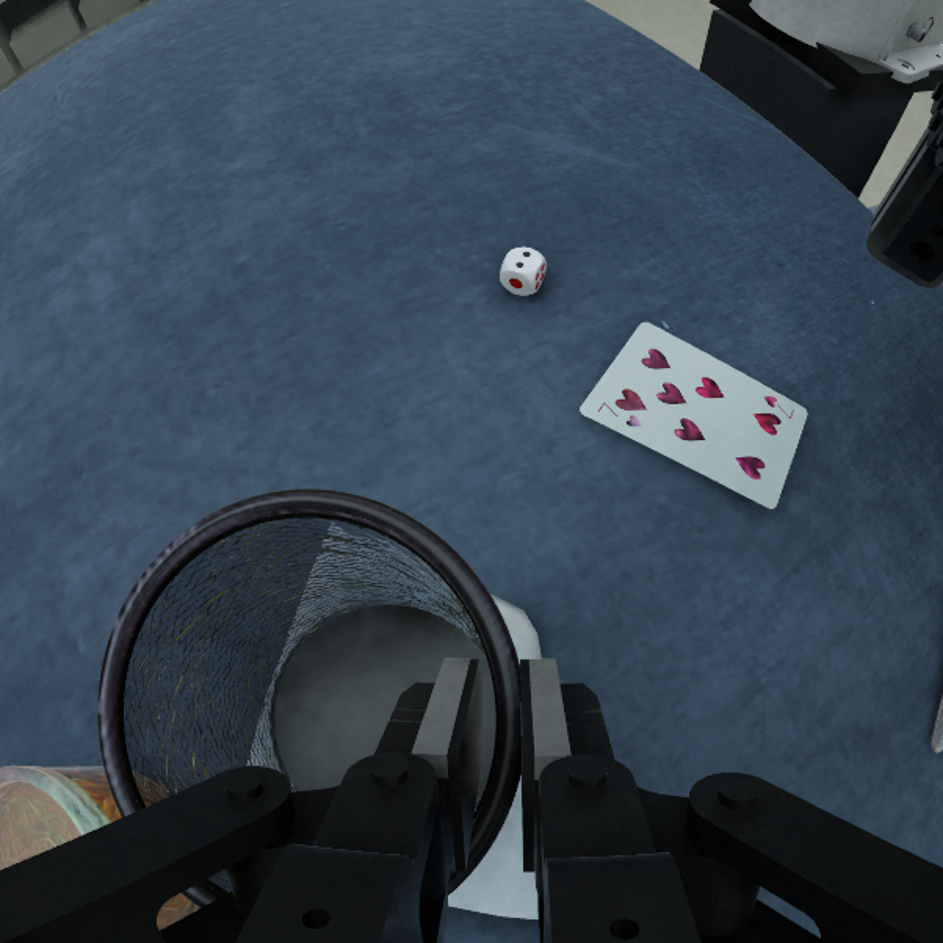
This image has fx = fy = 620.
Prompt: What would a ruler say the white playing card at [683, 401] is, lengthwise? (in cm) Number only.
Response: 8.7

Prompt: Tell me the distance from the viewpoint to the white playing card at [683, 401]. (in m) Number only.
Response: 0.254

